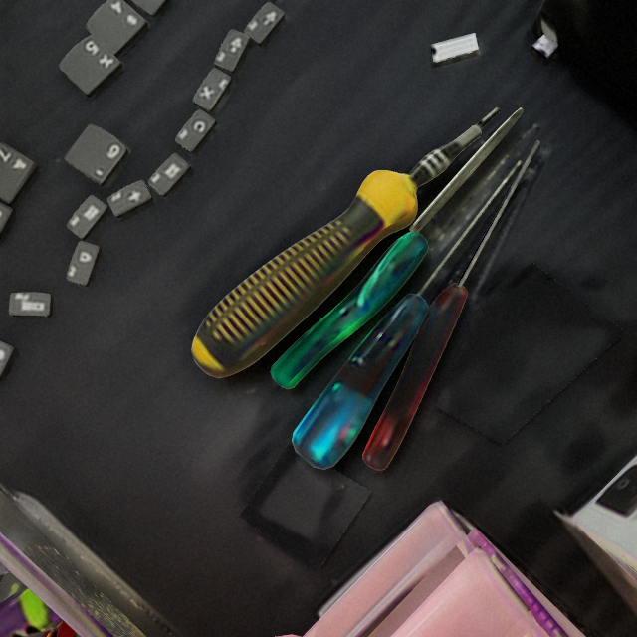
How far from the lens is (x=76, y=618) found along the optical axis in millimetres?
148

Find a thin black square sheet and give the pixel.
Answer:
[287, 505]

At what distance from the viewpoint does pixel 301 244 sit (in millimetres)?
185

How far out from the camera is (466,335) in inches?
7.62

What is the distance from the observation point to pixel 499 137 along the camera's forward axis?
7.58 inches

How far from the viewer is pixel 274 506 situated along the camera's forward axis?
191 millimetres

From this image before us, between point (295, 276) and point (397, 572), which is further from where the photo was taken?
point (295, 276)

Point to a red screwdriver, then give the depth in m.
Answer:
(418, 366), 0.186 m

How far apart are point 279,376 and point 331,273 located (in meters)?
0.03

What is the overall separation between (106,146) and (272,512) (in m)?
0.12

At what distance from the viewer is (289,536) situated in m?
0.19

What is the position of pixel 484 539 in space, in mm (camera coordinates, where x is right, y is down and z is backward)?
(44, 59, -174)

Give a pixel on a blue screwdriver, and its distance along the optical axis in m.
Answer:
(330, 429), 0.179 m

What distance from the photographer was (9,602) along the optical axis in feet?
0.57

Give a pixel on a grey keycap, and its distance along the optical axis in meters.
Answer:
(91,158), 0.205 meters

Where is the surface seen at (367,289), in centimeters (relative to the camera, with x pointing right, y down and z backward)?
(1.4, -0.8, -18.9)

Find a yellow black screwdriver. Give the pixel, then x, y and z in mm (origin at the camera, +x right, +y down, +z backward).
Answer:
(274,292), at (-12, -7, -179)

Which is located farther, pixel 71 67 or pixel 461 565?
pixel 71 67

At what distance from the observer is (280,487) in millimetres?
191

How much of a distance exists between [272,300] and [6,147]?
0.10 meters

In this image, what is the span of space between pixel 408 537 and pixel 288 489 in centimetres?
3.8

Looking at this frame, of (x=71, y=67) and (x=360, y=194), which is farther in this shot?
(x=71, y=67)
